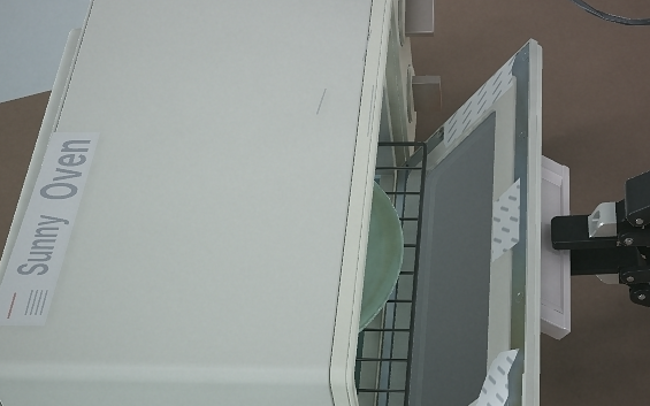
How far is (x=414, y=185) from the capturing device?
1042mm

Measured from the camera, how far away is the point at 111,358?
31.32 inches

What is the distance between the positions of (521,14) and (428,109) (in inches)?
7.75

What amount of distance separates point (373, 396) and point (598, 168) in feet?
0.900

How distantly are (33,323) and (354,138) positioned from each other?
0.690 feet

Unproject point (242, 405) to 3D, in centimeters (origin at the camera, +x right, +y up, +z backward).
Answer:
(-4.3, -10.6, -79.9)

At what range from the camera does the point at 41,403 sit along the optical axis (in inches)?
32.16

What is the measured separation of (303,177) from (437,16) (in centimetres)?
41.6

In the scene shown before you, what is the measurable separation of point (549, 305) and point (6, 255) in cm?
31.2

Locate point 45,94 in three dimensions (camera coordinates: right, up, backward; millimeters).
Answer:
(-226, 87, -1234)

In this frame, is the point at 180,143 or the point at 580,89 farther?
the point at 580,89

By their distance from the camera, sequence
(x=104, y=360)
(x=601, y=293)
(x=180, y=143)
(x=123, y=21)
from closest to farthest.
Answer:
(x=104, y=360), (x=180, y=143), (x=123, y=21), (x=601, y=293)

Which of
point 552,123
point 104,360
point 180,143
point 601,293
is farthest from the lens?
point 552,123

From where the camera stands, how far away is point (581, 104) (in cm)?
115.9

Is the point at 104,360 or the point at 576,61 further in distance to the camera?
the point at 576,61

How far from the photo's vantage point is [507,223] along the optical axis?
896 millimetres

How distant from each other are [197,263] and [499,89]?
260 millimetres

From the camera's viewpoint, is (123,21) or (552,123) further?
(552,123)

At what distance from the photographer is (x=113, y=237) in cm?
85.0

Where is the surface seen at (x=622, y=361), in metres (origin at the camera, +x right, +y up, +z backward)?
(0.196, -0.104, -1.002)

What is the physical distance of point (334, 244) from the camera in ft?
2.719

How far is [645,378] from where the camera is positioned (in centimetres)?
99.1

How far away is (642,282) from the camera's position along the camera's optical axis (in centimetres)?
90.8
